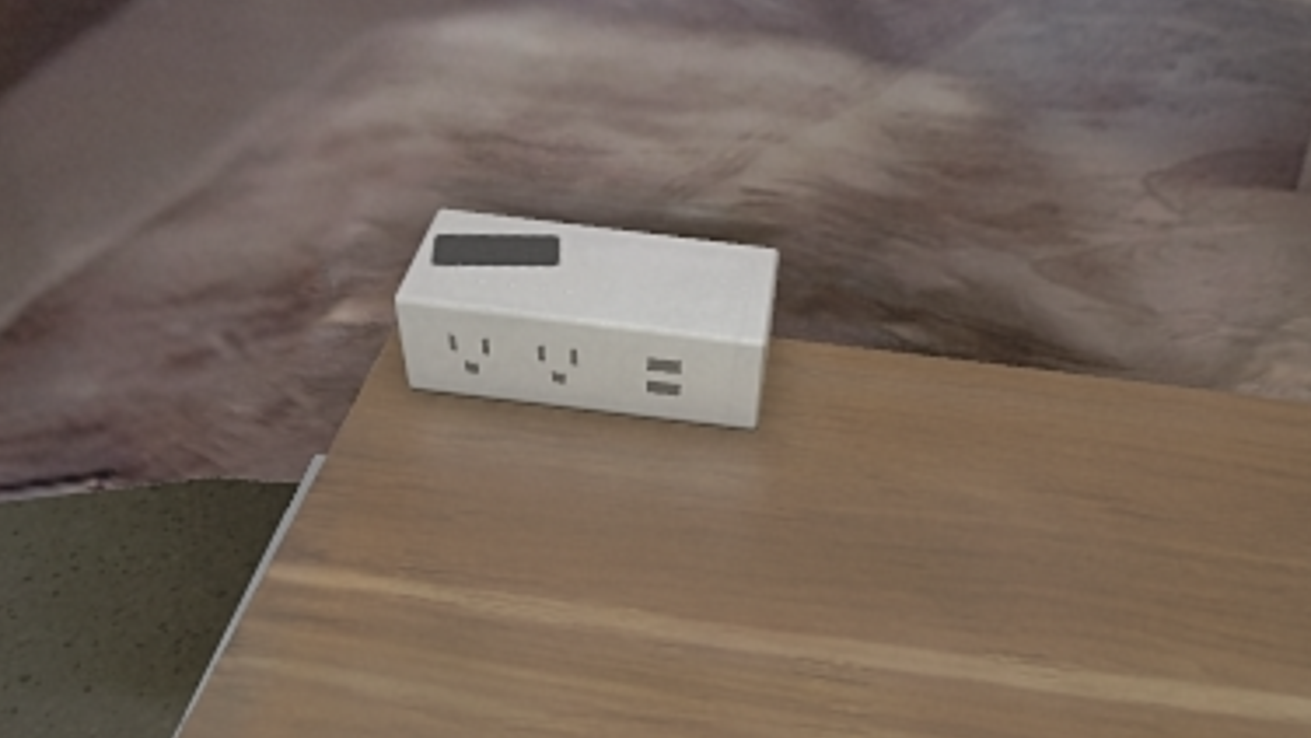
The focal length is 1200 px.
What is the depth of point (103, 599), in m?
1.472
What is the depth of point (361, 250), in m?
0.514
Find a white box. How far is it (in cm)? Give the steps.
Pixel: (533, 327)
Edges: (395, 295), (769, 340)
Apparent size = √((769 - 395)² + (340 - 295)²) = 377 px
Actual size ≈ 14.0 cm
Depth = focal length · actual size / apparent size = 1200 · 14.0 / 377 = 44.6 cm
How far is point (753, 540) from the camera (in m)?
0.439
